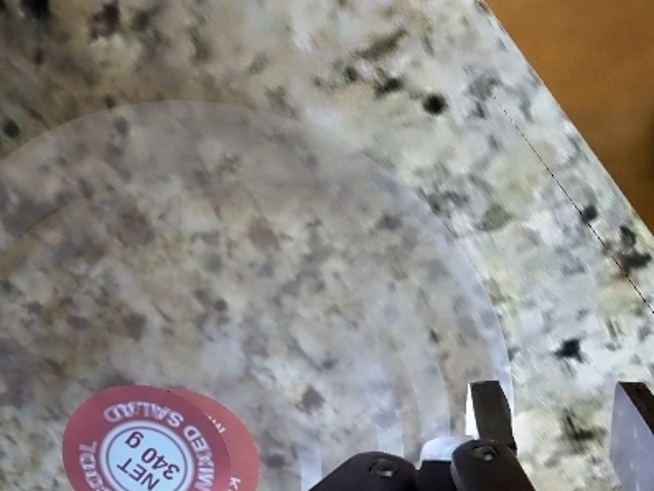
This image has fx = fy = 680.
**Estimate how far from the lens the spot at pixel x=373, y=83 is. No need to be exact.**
About 22 centimetres.

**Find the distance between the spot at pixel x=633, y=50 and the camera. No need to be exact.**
36 centimetres from the camera.

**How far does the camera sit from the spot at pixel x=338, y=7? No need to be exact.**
Close to 22 centimetres.

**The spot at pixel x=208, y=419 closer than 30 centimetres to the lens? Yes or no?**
Yes

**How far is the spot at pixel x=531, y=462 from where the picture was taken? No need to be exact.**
Approximately 24 centimetres.

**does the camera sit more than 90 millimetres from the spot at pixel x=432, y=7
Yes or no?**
Yes

